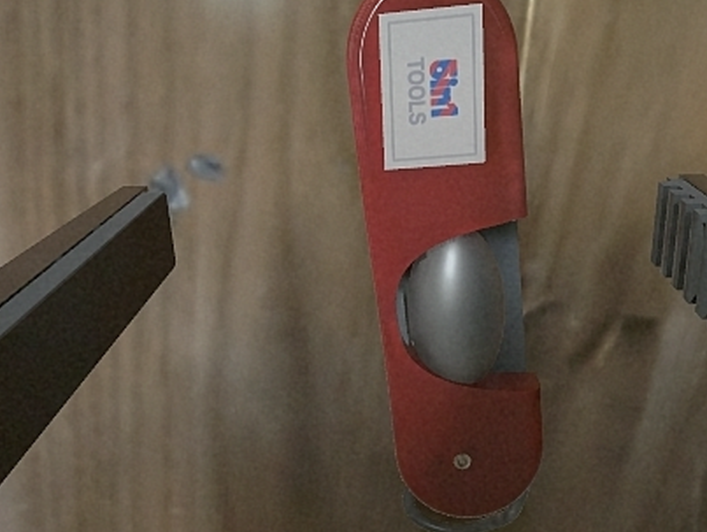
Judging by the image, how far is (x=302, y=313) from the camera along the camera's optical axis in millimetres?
174

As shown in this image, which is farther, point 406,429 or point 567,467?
point 567,467

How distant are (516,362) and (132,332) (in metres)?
0.096

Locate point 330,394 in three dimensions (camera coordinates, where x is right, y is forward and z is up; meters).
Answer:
(-0.006, 0.183, -0.033)

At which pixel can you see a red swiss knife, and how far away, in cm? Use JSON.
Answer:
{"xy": [432, 274], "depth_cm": 13.3}

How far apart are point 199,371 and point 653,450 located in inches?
4.84

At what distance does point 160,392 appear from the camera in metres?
0.186

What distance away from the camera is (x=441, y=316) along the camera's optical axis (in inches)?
5.27

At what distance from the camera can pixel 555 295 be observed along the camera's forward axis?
0.168 metres

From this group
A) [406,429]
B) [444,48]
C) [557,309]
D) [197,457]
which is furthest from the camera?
[197,457]

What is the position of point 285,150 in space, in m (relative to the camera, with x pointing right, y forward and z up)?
(-0.016, 0.158, 0.027)

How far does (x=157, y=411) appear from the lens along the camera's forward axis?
18.8cm

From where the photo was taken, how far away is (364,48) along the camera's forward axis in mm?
119

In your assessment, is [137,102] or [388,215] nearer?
[388,215]

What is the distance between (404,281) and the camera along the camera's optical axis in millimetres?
143

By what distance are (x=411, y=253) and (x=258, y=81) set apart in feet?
0.180

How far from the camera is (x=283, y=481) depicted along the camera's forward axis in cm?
19.5

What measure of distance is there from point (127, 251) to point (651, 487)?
16.3cm
